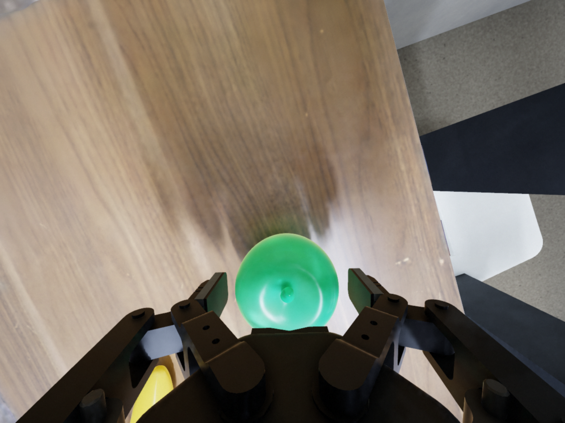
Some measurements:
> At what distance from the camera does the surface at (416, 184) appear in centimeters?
About 17.9 centimetres.
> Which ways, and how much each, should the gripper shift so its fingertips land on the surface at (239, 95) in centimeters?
Left: 4.0 centimetres / up: 14.4 centimetres / forward: 3.9 centimetres.
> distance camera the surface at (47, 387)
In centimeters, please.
About 20.7 centimetres.
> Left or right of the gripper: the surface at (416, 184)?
Right.
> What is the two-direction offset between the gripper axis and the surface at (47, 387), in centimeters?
Left: 24.3 centimetres / down: 13.6 centimetres.
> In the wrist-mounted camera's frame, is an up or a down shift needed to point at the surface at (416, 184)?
Up.
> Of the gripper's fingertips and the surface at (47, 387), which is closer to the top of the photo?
The gripper's fingertips.
